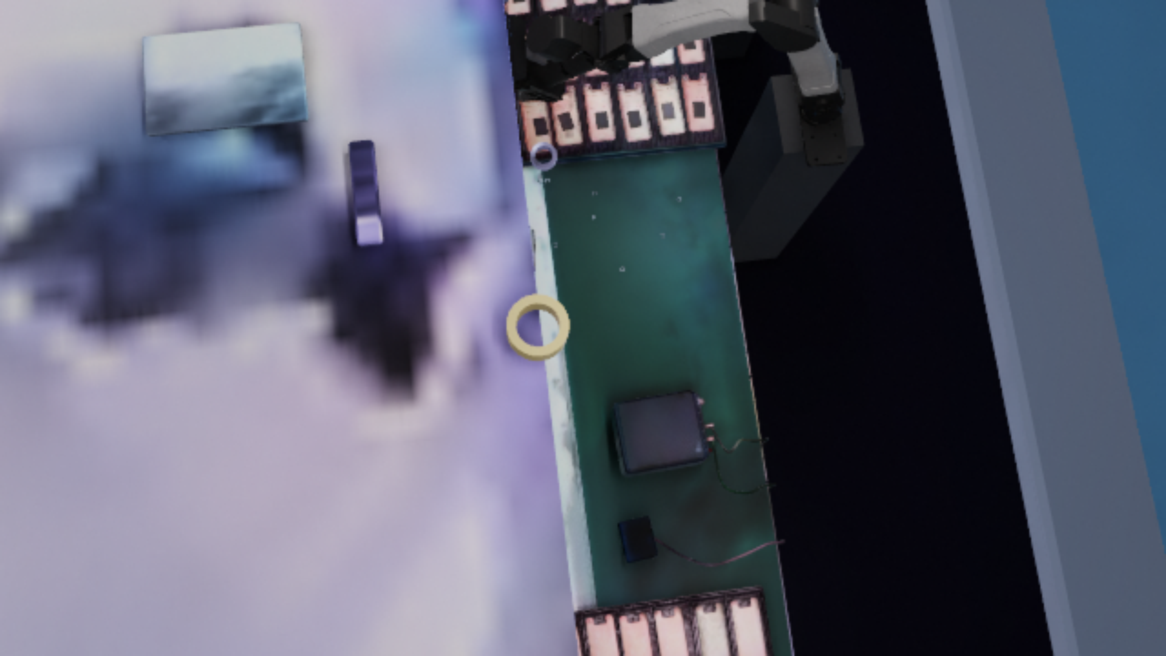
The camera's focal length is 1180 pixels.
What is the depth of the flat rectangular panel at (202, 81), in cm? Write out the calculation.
Physical size ≈ 19.7 cm
Edges: (144, 87), (303, 71)
Size in pixels = √((303 − 144)² + (87 − 71)²) = 160 px
Distance from the camera = focal length × physical size ÷ size in pixels = 1180 × 19.7 ÷ 160 = 145.3 cm
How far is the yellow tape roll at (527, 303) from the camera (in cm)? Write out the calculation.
Physical size ≈ 8.0 cm
Edges: (538, 293), (538, 360)
Size in pixels = 360 − 293 = 67 px
Distance from the camera = focal length × physical size ÷ size in pixels = 1180 × 8.0 ÷ 67 = 140.9 cm
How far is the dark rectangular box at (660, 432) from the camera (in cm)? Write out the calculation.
Physical size ≈ 15.6 cm
Edges: (616, 440), (712, 423)
Size in pixels = √((712 − 616)² + (440 − 423)²) = 97 px
Distance from the camera = focal length × physical size ÷ size in pixels = 1180 × 15.6 ÷ 97 = 189.8 cm
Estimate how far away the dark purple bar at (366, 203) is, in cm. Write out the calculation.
Physical size ≈ 13.4 cm
Edges: (360, 140), (370, 245)
Size in pixels = √((370 − 360)² + (245 − 140)²) = 105 px
Distance from the camera = focal length × physical size ÷ size in pixels = 1180 × 13.4 ÷ 105 = 150.6 cm
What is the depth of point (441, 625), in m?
1.363
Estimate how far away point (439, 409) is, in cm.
141.3
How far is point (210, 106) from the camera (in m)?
1.465
